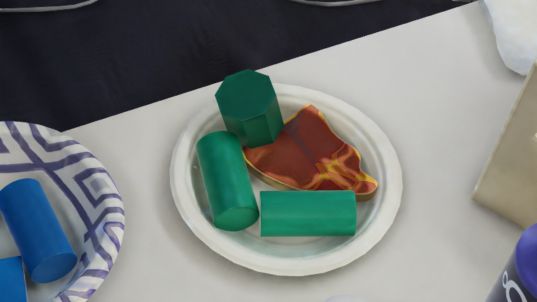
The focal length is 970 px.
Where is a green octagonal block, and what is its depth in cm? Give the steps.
Position in the image: (245, 114)
Opposite edges: (237, 72), (262, 145)
Size in pixels = √((262 - 237)² + (145 - 72)²) = 77 px
True size ≈ 5.2 cm
Depth = focal length · true size / size in pixels = 970 · 5.2 / 77 = 65.5 cm
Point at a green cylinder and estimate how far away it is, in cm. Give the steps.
Position in the image: (221, 163)
Opposite edges: (215, 131), (239, 230)
Size in pixels = √((239 - 215)² + (230 - 131)²) = 102 px
True size ≈ 6.6 cm
Depth = focal length · true size / size in pixels = 970 · 6.6 / 102 = 62.8 cm
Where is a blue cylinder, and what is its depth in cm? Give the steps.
Position in the image: (26, 232)
Opposite edges: (11, 182), (59, 278)
Size in pixels = √((59 - 11)² + (278 - 182)²) = 107 px
True size ≈ 6.6 cm
Depth = focal length · true size / size in pixels = 970 · 6.6 / 107 = 59.8 cm
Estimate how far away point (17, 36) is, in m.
1.694
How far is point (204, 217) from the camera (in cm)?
60.8
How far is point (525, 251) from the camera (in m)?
0.468
